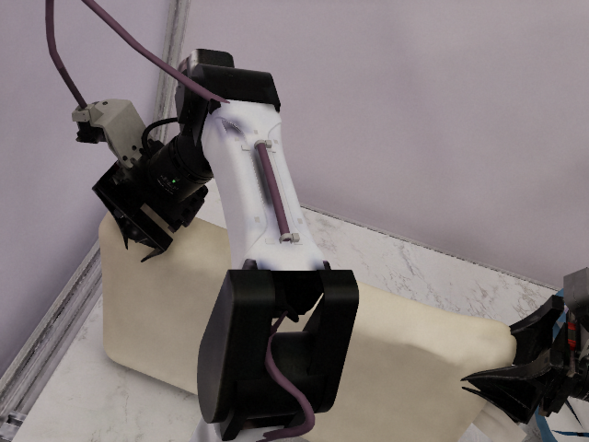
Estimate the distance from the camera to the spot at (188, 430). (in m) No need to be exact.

0.87 m

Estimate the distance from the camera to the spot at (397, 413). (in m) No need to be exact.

0.76 m

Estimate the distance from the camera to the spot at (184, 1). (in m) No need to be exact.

1.14 m

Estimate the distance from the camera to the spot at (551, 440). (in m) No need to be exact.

0.92 m

